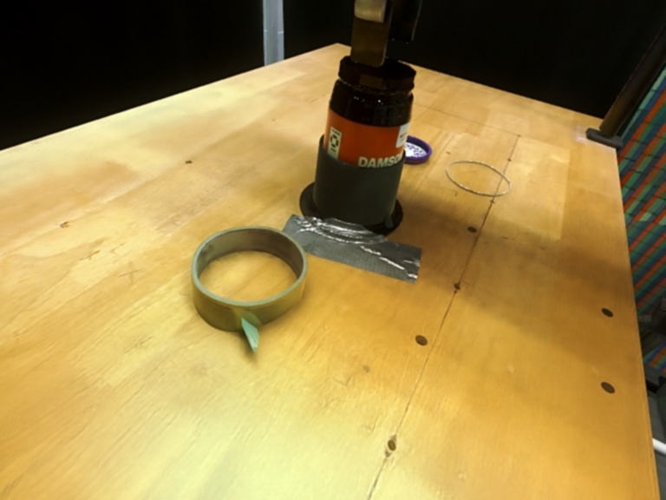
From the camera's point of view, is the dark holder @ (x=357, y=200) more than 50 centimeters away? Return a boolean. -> false
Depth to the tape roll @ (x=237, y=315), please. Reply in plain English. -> Seen from the camera, the tape roll @ (x=237, y=315) lies at a depth of 23.6 centimeters.
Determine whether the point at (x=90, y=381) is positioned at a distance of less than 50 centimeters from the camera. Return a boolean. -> true
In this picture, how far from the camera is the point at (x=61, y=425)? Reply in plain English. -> From the lens, the point at (x=61, y=425) is about 19.3 centimeters away.
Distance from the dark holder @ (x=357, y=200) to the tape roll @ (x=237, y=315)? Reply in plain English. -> The distance separating the tape roll @ (x=237, y=315) and the dark holder @ (x=357, y=200) is roughly 14.6 centimeters.
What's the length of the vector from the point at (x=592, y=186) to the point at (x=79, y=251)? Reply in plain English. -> The distance of the point at (x=592, y=186) from the point at (x=79, y=251) is about 57.8 centimeters.
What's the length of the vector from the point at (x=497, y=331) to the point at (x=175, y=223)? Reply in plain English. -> The vector from the point at (x=497, y=331) to the point at (x=175, y=223) has a length of 28.0 centimeters.
